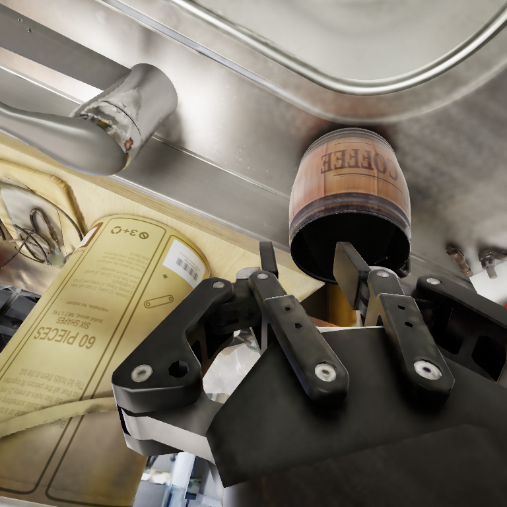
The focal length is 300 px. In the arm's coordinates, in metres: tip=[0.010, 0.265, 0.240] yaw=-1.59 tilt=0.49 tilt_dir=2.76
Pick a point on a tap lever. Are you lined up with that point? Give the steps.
Tap lever: pixel (99, 155)
Spot straight below the gripper: (311, 131)
Offset right in the image ≈ -0.134 m
Offset up in the image ≈ 0.027 m, after correcting for the viewing angle (in raw pixels, the point is below the landing spot)
Image right, in the arm's axes = (cos(yaw), sin(yaw)) = (cos(-1.59), sin(-1.59)) = (-0.019, -1.000)
Image up, in the arm's axes = (-sin(yaw), cos(yaw)) = (1.000, -0.019)
Move = offset right × image right + offset up × image up = -0.134 × (-0.019, -1.000) + 0.027 × (1.000, -0.019) = (0.030, 0.133) m
New position = tip + move = (0.010, 0.265) + (0.030, 0.133) = (0.040, 0.398) m
Length of the move = √(0.030² + 0.133²) = 0.136 m
Lined up (within 0.02 m)? 0.136 ≥ 0.02, so no
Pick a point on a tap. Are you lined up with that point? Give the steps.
Tap: pixel (150, 101)
Spot straight below the gripper: (311, 131)
Offset right in the image ≈ -0.123 m
Offset up in the image ≈ 0.035 m
Image right, in the arm's axes = (cos(yaw), sin(yaw)) = (cos(-1.59), sin(-1.59)) = (-0.019, -1.000)
Image up, in the arm's axes = (-sin(yaw), cos(yaw)) = (1.000, -0.019)
Move = offset right × image right + offset up × image up = -0.123 × (-0.019, -1.000) + 0.035 × (1.000, -0.019) = (0.037, 0.122) m
New position = tip + move = (0.010, 0.265) + (0.037, 0.122) = (0.047, 0.387) m
Length of the move = √(0.037² + 0.122²) = 0.127 m
Lined up (within 0.02 m)? 0.127 ≥ 0.02, so no
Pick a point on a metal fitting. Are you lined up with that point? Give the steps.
Metal fitting: pixel (486, 255)
Spot straight below the gripper: (311, 131)
Offset right in the image ≈ 0.213 m
Offset up in the image ≈ -0.122 m
Image right, in the arm's axes = (cos(yaw), sin(yaw)) = (cos(-1.59), sin(-1.59)) = (-0.019, -1.000)
Image up, in the arm's axes = (-sin(yaw), cos(yaw)) = (1.000, -0.019)
Move = offset right × image right + offset up × image up = 0.213 × (-0.019, -1.000) + (-0.122) × (1.000, -0.019) = (-0.126, -0.211) m
New position = tip + move = (0.010, 0.265) + (-0.126, -0.211) = (-0.116, 0.054) m
Length of the move = √((-0.126)² + (-0.211)²) = 0.246 m
Lined up (within 0.02 m)? 0.246 ≥ 0.02, so no
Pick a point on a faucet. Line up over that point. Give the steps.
Faucet: pixel (53, 56)
Spot straight below the gripper: (311, 131)
Offset right in the image ≈ -0.181 m
Offset up in the image ≈ 0.063 m
Image right, in the arm's axes = (cos(yaw), sin(yaw)) = (cos(-1.59), sin(-1.59)) = (-0.019, -1.000)
Image up, in the arm's axes = (-sin(yaw), cos(yaw)) = (1.000, -0.019)
Move = offset right × image right + offset up × image up = -0.181 × (-0.019, -1.000) + 0.063 × (1.000, -0.019) = (0.066, 0.180) m
New position = tip + move = (0.010, 0.265) + (0.066, 0.180) = (0.076, 0.445) m
Length of the move = √(0.066² + 0.180²) = 0.192 m
Lined up before moving (within 0.02 m)? 0.192 ≥ 0.02, so no
